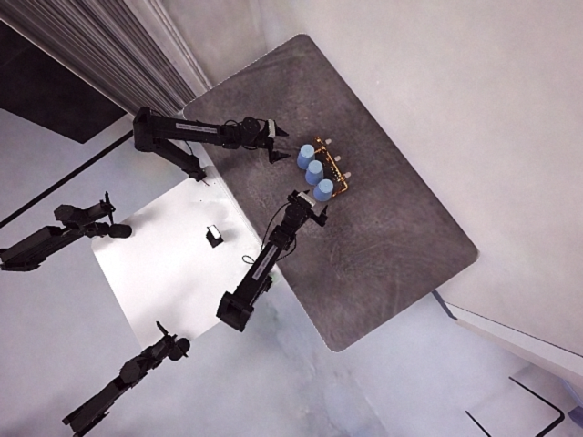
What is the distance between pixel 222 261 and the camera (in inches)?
38.81

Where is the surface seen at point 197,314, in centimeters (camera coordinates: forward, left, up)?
(96.2, 42.9, -43.8)

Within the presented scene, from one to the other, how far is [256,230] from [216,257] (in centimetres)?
22.4

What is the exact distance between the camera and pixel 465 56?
551mm

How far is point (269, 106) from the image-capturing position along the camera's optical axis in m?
1.072

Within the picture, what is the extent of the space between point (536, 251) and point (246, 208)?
107.8cm

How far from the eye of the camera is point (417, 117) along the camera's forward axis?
0.795 metres

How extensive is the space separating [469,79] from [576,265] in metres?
0.611

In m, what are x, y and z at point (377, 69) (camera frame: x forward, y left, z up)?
(0.831, -0.339, 0.586)

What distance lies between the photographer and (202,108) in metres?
1.100

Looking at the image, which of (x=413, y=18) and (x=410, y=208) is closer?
(x=413, y=18)

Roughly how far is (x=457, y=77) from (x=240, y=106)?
896 millimetres

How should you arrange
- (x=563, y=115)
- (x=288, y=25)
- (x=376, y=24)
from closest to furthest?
1. (x=563, y=115)
2. (x=376, y=24)
3. (x=288, y=25)

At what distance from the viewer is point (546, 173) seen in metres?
0.542

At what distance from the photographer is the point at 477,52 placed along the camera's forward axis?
1.714 feet

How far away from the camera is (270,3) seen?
49.45 inches

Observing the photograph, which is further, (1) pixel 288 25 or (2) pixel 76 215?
(1) pixel 288 25
